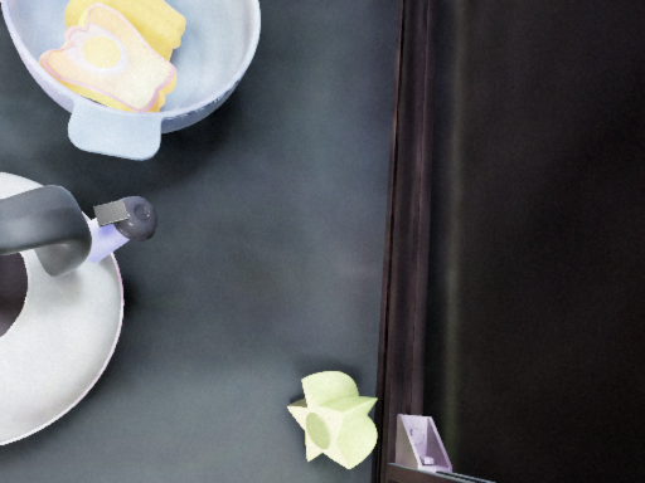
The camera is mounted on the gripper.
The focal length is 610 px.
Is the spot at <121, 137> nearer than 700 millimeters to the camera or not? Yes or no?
Yes

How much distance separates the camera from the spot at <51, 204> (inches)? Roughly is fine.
Roughly 8 inches

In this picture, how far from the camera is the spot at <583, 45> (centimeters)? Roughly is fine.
Roughly 26 centimeters

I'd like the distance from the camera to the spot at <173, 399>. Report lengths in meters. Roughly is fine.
Roughly 0.30 meters

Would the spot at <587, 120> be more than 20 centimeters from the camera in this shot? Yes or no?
Yes

